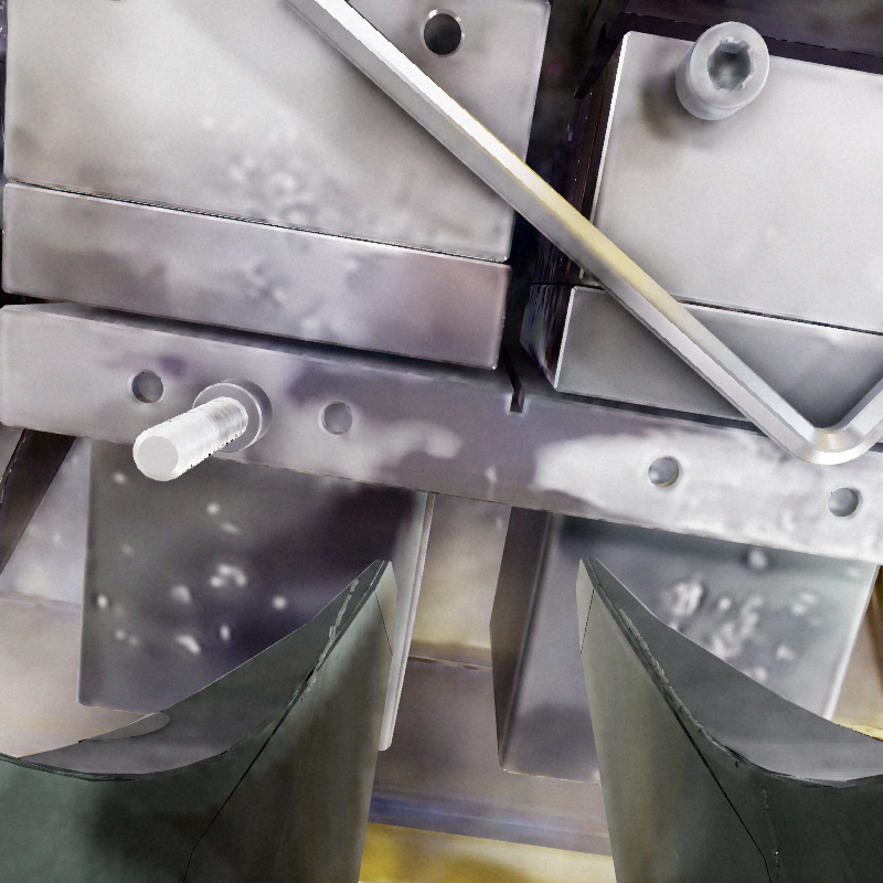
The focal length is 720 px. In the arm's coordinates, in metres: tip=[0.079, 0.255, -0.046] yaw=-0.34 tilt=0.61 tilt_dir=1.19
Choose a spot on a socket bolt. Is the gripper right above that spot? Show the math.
Socket bolt: at (732, 56)
Spot straight below the gripper: (481, 498)
Gap right in the picture ≈ 0.051 m
Gap up in the picture ≈ 0.095 m
Picture right, in the arm's axes = (cos(yaw), sin(yaw)) = (cos(-0.34), sin(-0.34)) = (0.943, -0.333)
Picture up, in the arm's axes = (-sin(yaw), cos(yaw)) = (0.333, 0.943)
Move = gap right · picture right + gap up · picture up = 0.051 · (0.943, -0.333) + 0.095 · (0.333, 0.943) = (0.080, 0.073) m
New position = tip + move = (0.079, 0.255) + (0.080, 0.073) = (0.159, 0.328) m
Length of the move = √(0.080² + 0.073²) = 0.108 m
Lined up (within 0.02 m)? 0.108 ≥ 0.02, so no
